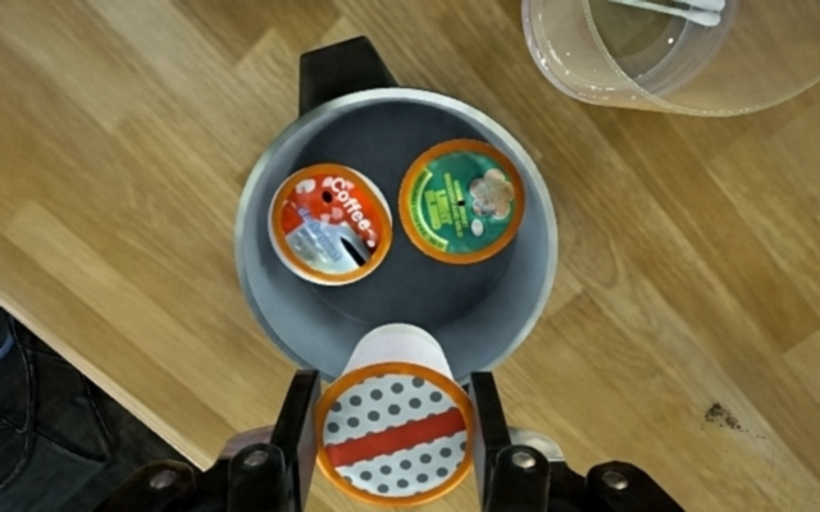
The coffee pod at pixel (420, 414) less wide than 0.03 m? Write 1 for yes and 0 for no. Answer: 0
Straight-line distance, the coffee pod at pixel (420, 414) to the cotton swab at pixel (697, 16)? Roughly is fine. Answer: 0.20 m
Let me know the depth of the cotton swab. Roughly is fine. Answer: 0.22 m
